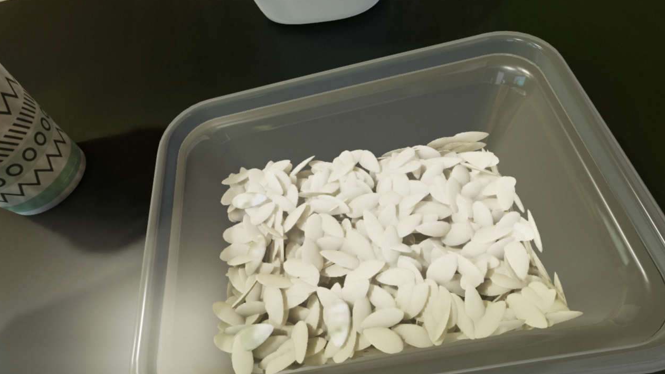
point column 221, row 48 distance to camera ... 13 inches.
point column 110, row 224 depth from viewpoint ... 10 inches.
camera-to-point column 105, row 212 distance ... 10 inches.
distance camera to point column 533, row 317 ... 6 inches.
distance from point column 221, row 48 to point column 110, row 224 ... 6 inches.
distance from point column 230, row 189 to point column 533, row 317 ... 6 inches.
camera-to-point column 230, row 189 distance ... 8 inches.
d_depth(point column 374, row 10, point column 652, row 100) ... 3 inches.
